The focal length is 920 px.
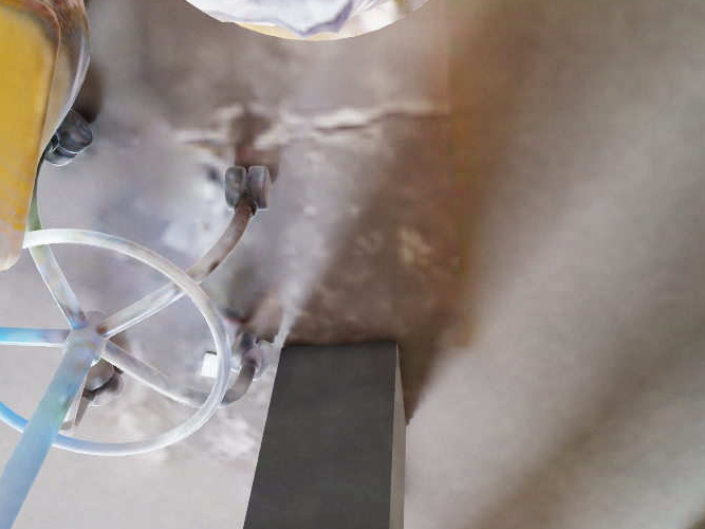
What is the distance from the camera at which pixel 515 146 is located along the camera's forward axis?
96.9cm

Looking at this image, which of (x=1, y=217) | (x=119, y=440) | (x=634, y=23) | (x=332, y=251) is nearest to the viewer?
(x=1, y=217)

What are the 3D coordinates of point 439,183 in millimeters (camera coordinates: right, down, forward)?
(94, -88, 1000)

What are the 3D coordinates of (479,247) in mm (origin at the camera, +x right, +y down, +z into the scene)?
(144, -20, 1040)

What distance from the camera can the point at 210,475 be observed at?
1.262 meters

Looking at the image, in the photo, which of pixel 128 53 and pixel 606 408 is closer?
pixel 128 53

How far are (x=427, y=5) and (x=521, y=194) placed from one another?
0.234 meters

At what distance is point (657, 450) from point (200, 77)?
0.741m

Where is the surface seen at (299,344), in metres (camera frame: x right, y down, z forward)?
(-0.063, 0.096, 1.132)

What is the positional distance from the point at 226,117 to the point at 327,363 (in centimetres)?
31.3

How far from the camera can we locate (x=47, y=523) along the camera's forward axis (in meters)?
1.329

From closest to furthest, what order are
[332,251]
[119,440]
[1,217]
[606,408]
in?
[1,217], [332,251], [606,408], [119,440]

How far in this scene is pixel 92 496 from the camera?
51.02 inches

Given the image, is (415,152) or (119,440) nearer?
(415,152)

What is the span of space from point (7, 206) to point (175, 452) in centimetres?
62.0

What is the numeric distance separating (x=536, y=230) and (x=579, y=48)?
0.705ft

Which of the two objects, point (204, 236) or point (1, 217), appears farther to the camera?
point (204, 236)

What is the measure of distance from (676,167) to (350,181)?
353mm

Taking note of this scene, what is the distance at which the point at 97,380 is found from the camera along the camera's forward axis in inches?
44.26

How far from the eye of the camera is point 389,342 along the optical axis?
111.8cm

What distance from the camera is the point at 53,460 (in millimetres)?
1263

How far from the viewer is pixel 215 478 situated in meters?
1.264

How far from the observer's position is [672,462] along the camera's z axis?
3.940 ft
